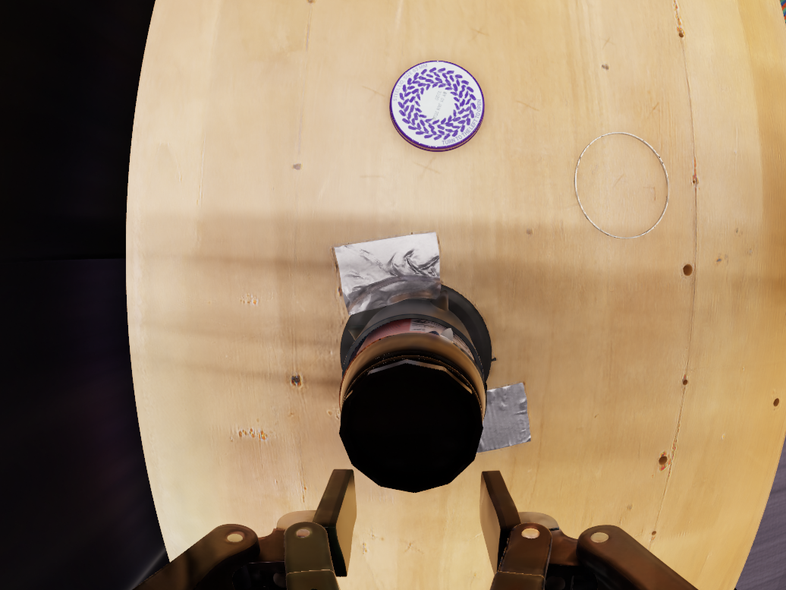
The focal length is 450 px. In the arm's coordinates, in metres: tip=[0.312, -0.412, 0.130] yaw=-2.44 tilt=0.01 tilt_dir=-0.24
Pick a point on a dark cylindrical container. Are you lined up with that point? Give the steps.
Dark cylindrical container: pixel (404, 431)
Where the gripper would land: (418, 454)
Error right in the picture ≈ -0.007 m
Error up in the picture ≈ 0.011 m
Picture right, in the arm's axes = (cos(yaw), sin(yaw)) = (cos(-2.44), sin(-2.44)) = (-0.764, -0.645)
Picture up, in the arm's axes = (-sin(yaw), cos(yaw)) = (0.645, -0.764)
Move = error right * picture right + error up * picture up = -0.007 * (-0.764, -0.645) + 0.011 * (0.645, -0.764) = (0.012, -0.004) m
Goal = tip + move = (0.312, -0.412) + (0.012, -0.004) = (0.324, -0.416) m
Length of the move = sqrt(0.012^2 + (-0.004)^2) = 0.013 m
Lined up (within 0.02 m)? 0.013 < 0.02, so yes
